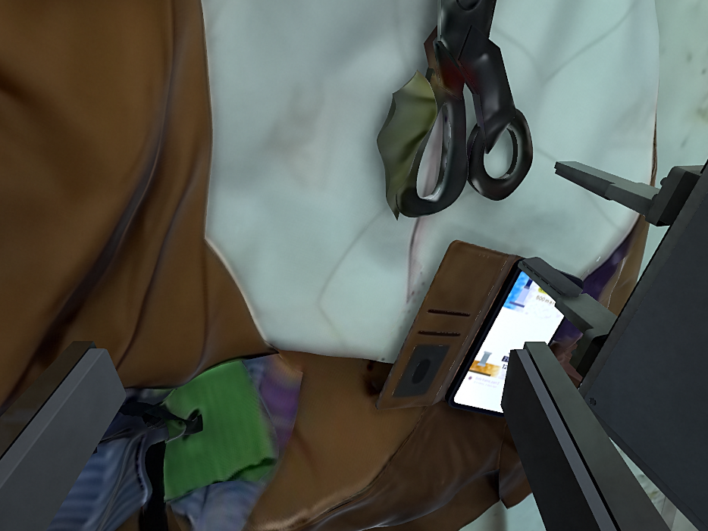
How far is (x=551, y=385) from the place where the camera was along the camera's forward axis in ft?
0.24

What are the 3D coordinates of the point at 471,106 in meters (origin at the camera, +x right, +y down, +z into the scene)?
(0.084, -0.113, 0.296)

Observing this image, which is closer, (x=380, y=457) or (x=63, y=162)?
(x=63, y=162)

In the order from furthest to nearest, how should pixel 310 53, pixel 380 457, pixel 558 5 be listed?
pixel 380 457 > pixel 558 5 > pixel 310 53

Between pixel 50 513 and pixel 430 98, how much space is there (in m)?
0.26

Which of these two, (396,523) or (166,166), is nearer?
(166,166)

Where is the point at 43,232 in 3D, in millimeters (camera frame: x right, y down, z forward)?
(-111, -12, 149)

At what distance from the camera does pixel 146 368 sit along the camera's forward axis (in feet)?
0.76

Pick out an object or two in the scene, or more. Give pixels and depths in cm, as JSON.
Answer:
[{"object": "green cloth scrap", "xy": [230, 445], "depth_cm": 30.5}, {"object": "black scissors", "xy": [481, 69], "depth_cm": 26.2}, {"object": "black cord", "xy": [155, 476], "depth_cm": 27.2}]

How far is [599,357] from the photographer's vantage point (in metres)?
0.22

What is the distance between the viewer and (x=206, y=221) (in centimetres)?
25.5

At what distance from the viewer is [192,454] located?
0.29 meters

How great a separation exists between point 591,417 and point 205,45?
22.6 centimetres

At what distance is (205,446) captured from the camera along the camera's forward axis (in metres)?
0.30

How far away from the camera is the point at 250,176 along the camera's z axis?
269mm

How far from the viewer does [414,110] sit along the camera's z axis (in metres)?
0.26

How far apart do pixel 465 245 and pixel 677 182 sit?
15.5 centimetres

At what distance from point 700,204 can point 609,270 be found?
0.25 meters
